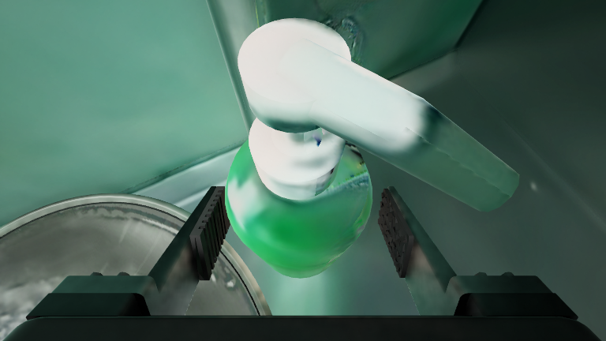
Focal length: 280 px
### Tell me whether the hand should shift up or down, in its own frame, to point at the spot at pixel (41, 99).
up

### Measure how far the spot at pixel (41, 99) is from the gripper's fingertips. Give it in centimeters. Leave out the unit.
13.5

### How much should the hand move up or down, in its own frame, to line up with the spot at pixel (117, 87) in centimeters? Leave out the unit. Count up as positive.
5.6

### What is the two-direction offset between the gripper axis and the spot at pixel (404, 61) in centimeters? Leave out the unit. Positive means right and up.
[9.4, 5.7]

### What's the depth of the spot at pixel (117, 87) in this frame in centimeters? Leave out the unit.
14.6

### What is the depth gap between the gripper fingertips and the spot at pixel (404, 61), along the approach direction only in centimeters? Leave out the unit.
15.2

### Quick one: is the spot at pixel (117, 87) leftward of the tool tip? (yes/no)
yes

